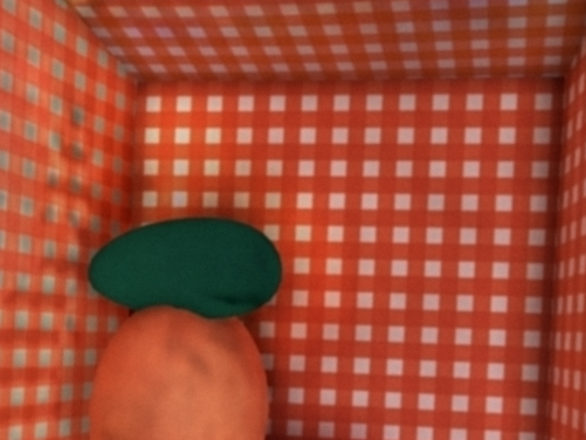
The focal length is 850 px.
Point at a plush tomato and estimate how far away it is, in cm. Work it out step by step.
Pixel: (157, 437)
Opposite edges: (93, 382), (266, 382)
Size in pixels = 266 - 93 = 173 px
True size ~ 5.1 cm
Distance from the camera = focal length * true size / size in pixels = 850 * 5.1 / 173 = 25.1 cm
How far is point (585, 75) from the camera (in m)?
0.248
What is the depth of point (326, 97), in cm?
28.1
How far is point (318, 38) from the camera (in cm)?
25.9
